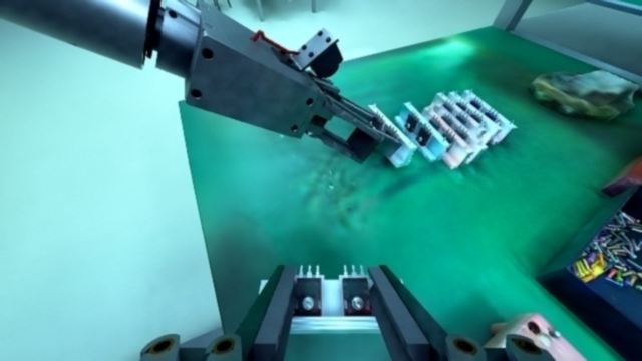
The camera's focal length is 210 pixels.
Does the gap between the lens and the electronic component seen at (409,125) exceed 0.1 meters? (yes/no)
yes
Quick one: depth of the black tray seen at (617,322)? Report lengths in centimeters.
~15.6 centimeters
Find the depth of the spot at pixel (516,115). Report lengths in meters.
~0.340 meters
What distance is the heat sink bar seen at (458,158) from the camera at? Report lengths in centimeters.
~26.9 centimeters
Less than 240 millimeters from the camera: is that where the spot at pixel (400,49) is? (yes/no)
no
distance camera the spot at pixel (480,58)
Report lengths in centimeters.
~45.3 centimeters
